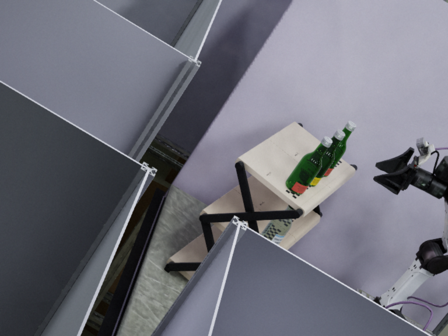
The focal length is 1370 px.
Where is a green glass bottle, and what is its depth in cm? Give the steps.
Position in the image: (301, 172)
Edges: (291, 191), (324, 145)
Size in pixels = sqrt((324 - 291)**2 + (191 - 145)**2) = 57 px
True size ~ 16.5 cm
Distance = focal length * true size / size in pixels = 1370 * 16.5 / 57 = 396.6 cm
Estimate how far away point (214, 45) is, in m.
4.585
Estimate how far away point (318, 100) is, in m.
4.351
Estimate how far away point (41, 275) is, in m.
2.691
